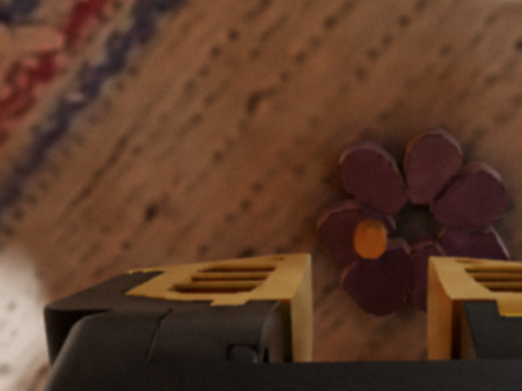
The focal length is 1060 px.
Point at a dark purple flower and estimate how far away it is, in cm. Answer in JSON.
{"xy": [387, 280], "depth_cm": 20.0}
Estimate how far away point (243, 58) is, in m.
0.19
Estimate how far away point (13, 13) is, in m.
0.19
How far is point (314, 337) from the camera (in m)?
0.21
